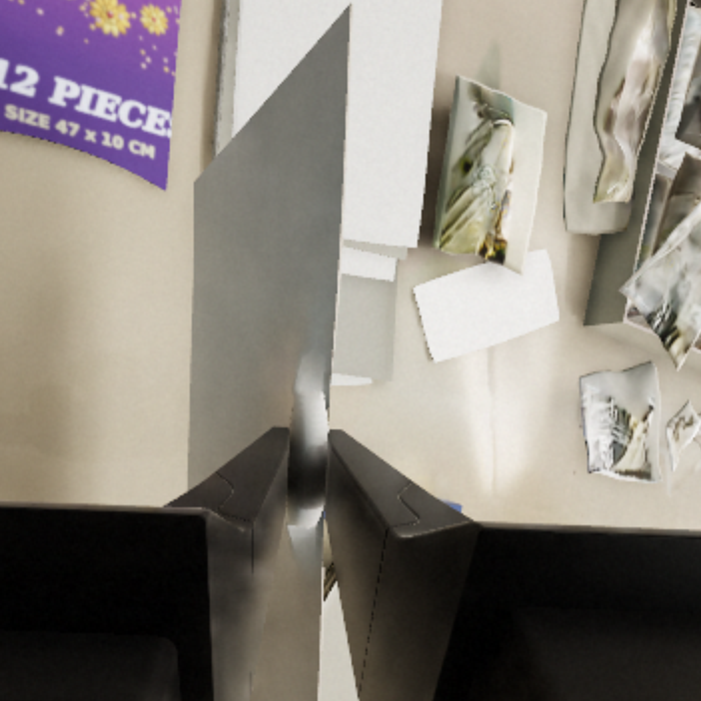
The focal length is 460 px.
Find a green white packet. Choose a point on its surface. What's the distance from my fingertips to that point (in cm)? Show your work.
Where the fingertips would meet: at (302, 448), depth ≈ 11.6 cm
Green white packet: at (490, 138), depth ≈ 31.5 cm
Forward = object depth - fingertip depth = 31.5 - 11.6 = 19.9 cm
Right of the fingertips ≈ 13.3 cm
Down from the fingertips ≈ -20.0 cm
Distance = √(forward² + right² + down²) = √(19.9² + 13.3² + (-20.0)²) = 31.2 cm
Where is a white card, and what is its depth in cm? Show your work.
Position in the image: (482, 294)
Opposite edges: (477, 265), (501, 343)
Apparent size = √((501 - 477)² + (343 - 265)²) = 82 px
Actual size ≈ 6.4 cm
Depth = focal length · actual size / apparent size = 460 · 6.4 / 82 = 35.9 cm
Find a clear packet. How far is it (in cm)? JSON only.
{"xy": [634, 96], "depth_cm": 35.1}
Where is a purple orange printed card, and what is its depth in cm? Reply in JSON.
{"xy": [62, 78], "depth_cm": 23.9}
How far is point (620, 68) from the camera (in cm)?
34.3
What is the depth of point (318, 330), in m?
0.12
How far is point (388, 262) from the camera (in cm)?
31.5
